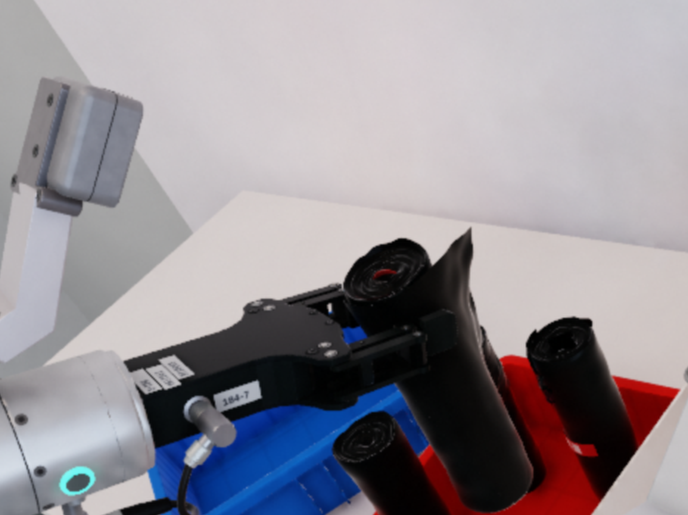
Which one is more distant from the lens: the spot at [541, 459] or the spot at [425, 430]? the spot at [541, 459]
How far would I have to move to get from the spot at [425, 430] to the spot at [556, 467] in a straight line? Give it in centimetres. 27.2 centimeters
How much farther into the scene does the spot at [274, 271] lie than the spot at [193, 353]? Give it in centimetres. 77.0 centimeters
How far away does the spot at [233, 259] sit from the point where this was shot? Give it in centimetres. 130.0 centimeters
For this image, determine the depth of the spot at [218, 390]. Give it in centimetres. 43.6 centimeters
